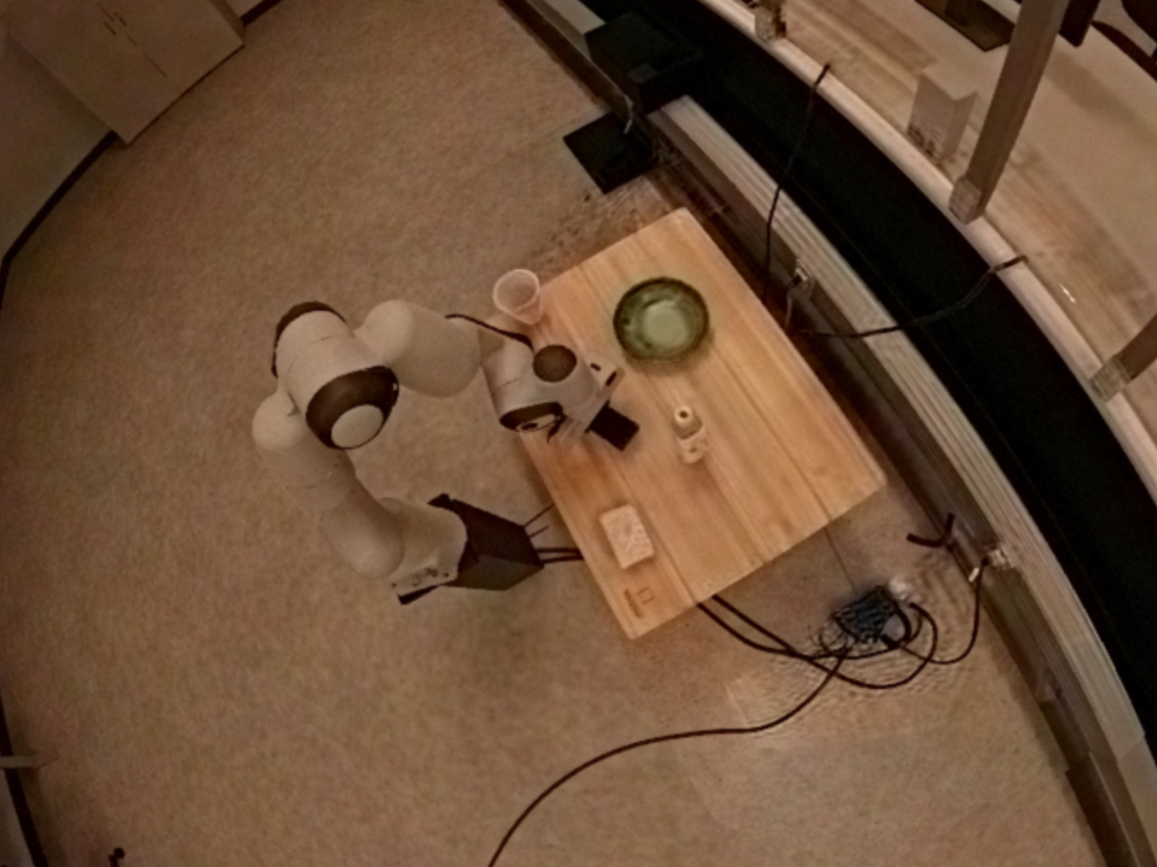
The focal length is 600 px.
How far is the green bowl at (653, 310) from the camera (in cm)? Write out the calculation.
Actual size: about 20.6 cm
Edges: (613, 320), (709, 320)
Size in the image = 709 - 613 = 96 px
Depth = focal length * actual size / size in the image = 600 * 20.6 / 96 = 128.8 cm
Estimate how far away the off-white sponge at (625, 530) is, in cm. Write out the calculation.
Actual size: about 11.6 cm
Edges: (615, 509), (640, 562)
Size in the image = sqrt((640 - 615)^2 + (562 - 509)^2) = 59 px
Depth = focal length * actual size / size in the image = 600 * 11.6 / 59 = 118.0 cm
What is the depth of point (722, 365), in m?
1.240
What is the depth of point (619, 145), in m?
2.019
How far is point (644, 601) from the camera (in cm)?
111.3
